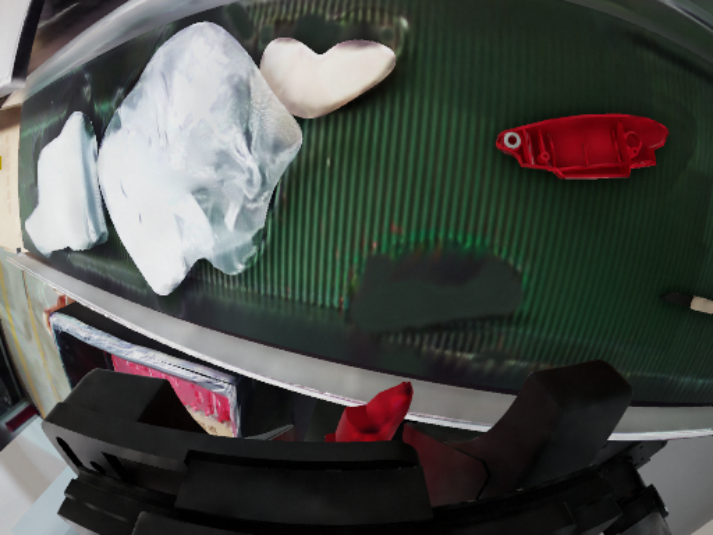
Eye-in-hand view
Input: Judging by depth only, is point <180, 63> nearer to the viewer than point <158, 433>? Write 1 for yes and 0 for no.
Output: 0
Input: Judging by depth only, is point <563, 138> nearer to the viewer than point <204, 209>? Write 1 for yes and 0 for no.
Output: 1
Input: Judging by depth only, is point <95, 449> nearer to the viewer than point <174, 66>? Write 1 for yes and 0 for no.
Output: 1
